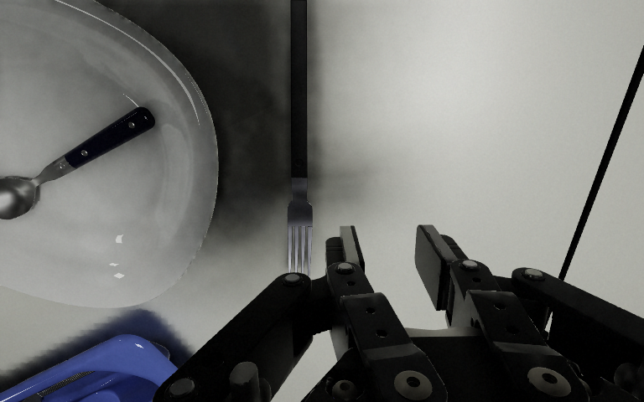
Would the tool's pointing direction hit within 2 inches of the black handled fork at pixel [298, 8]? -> No.
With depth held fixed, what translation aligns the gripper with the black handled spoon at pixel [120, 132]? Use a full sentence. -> The end effector points straight at the black handled spoon after shifting 6 inches to the left and 2 inches up.
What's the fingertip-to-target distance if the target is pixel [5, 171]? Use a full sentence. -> The separation between the fingertips and pixel [5, 171] measures 11 inches.
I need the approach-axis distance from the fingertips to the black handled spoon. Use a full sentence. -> Measured along the approach axis, the fingertips are short of the black handled spoon by 3 inches.
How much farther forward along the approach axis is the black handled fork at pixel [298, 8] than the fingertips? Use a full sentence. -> The black handled fork at pixel [298, 8] lies ahead of the gripper tips, along the gripper axis, by 4 inches.
